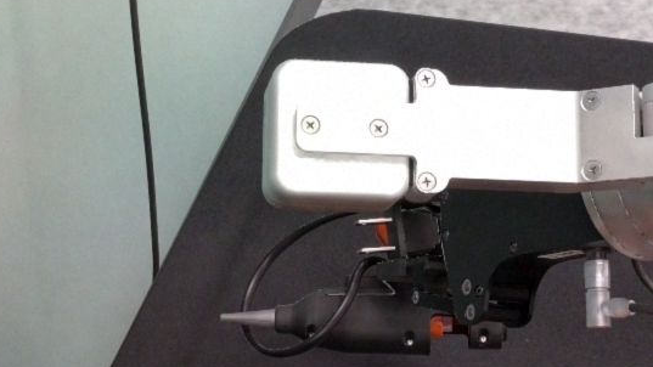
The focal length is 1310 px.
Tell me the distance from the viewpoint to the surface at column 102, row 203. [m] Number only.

1.39

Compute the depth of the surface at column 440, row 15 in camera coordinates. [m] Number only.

2.07

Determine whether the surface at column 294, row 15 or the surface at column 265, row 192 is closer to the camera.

surface at column 265, row 192

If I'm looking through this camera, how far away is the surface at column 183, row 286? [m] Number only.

0.71

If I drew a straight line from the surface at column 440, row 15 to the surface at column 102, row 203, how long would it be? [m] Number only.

0.85

